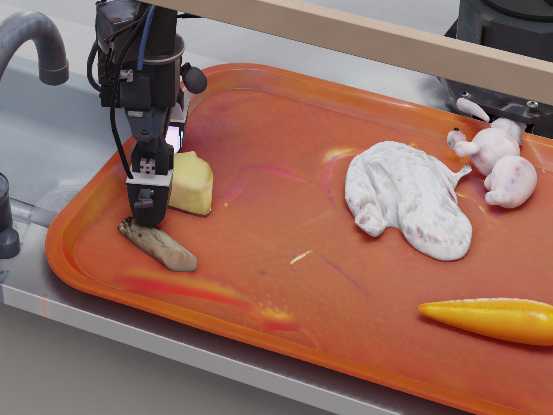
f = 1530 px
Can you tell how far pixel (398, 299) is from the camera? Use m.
Pixel (398, 299) sits about 1.025 meters away.
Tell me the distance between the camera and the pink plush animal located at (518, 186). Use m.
I'd estimate 1.093 meters.
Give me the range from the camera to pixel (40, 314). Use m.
I'd say 1.037 meters.
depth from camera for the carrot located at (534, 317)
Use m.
Maybe 0.974 meters.
